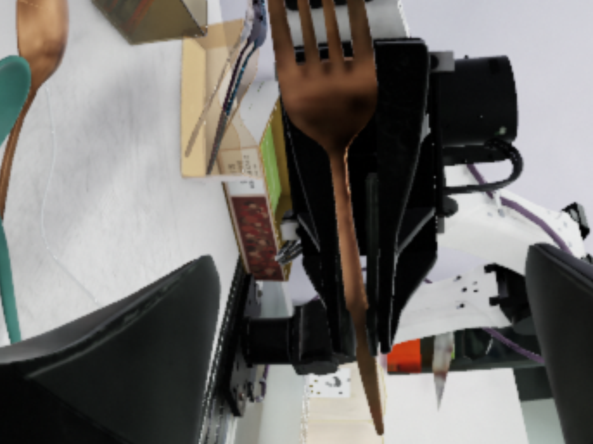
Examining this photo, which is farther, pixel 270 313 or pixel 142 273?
pixel 270 313

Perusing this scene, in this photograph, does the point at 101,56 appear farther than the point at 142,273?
No

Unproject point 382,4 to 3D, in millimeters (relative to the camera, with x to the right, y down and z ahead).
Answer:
(36, -98, 223)

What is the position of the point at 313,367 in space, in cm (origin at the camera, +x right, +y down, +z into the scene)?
(1.8, 17.2, 61.8)

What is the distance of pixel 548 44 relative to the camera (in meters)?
0.693

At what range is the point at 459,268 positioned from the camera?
3.244ft

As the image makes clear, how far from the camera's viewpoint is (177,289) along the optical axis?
12.6 centimetres

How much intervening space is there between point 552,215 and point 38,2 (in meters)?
0.430

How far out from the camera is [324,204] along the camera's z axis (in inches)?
7.89

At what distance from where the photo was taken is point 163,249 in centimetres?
47.5

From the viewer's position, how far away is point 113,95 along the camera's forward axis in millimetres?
384

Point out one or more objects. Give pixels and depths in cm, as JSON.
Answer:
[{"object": "copper fork", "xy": [344, 107], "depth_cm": 14.3}, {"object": "amber utensil tray", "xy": [206, 154], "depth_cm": 51.1}, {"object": "copper spoon", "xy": [31, 2], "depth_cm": 17.3}]

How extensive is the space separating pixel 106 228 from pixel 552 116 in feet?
2.270

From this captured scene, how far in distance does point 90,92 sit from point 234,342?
0.380 metres

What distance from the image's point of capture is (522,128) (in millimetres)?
787

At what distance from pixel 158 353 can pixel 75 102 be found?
27.0 centimetres

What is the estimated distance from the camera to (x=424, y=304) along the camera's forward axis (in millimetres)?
560

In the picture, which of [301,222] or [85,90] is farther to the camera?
[85,90]
